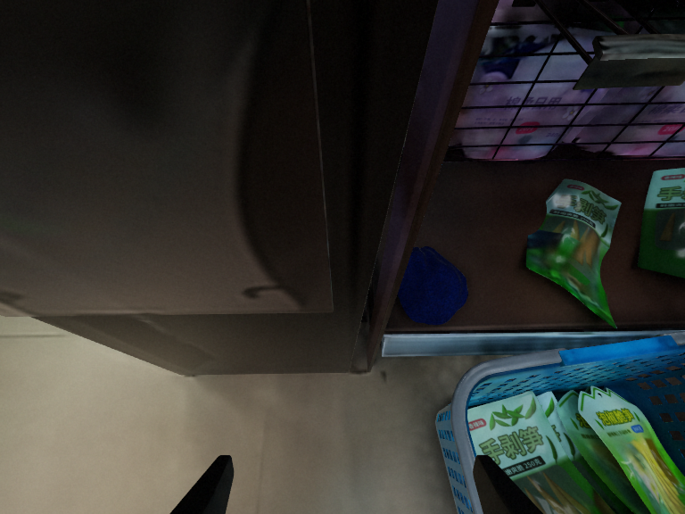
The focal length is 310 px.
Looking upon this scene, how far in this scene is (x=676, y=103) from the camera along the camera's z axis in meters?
0.458

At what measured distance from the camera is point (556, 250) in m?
0.442

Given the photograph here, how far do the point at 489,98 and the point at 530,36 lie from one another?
0.082 m

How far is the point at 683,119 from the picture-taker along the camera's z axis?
49.0cm

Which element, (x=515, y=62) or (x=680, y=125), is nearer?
(x=515, y=62)

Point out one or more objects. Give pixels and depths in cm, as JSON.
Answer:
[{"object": "hanging price tags", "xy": [654, 67], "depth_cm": 21.1}, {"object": "dark blue cloth", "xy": [437, 291], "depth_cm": 41.0}, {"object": "green snack packet", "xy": [647, 478], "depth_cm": 38.9}, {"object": "bamboo packet", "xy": [559, 248], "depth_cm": 44.4}]

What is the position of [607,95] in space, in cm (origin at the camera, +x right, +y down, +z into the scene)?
(42.1, -25.7, 48.9)

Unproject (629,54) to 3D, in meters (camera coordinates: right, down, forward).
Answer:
(0.182, -0.128, 0.196)

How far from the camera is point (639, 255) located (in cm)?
44.8

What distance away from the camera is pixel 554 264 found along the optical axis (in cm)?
42.9

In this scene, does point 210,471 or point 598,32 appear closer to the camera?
point 210,471

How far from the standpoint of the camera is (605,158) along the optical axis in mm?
552

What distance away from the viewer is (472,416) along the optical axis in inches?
17.66

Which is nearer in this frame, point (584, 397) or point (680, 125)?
point (584, 397)

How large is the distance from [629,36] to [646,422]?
54.0cm

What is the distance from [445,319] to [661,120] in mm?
489

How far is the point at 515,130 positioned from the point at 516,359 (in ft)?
1.233

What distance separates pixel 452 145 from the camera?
1.712 ft
